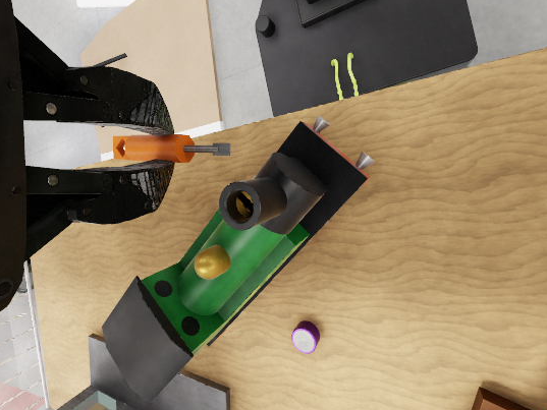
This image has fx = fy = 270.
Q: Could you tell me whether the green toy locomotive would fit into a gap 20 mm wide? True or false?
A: false
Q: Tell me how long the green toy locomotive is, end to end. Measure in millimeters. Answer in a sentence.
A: It measures roughly 141 mm.
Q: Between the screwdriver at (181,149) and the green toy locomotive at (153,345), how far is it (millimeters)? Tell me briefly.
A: approx 112 mm
